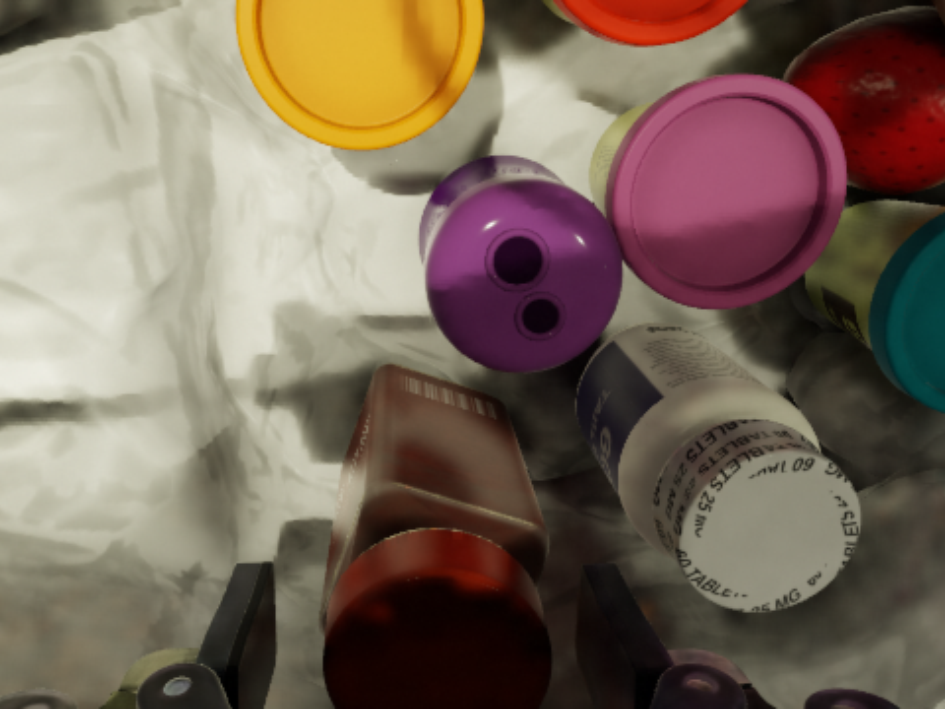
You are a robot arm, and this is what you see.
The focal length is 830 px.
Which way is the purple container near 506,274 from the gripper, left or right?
Right.
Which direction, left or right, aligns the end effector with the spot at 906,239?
Right.
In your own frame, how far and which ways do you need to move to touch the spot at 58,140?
Left by 8.4 cm, up by 9.1 cm, forward by 4.3 cm.
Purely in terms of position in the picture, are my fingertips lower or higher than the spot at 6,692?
Higher.
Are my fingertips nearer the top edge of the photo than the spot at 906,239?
No.
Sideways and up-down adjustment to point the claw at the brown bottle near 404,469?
Left by 0.4 cm, up by 2.0 cm.
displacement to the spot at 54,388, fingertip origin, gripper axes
Left by 8.5 cm, up by 3.4 cm, forward by 3.1 cm.
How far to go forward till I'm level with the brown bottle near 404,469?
Roughly 1.6 cm.
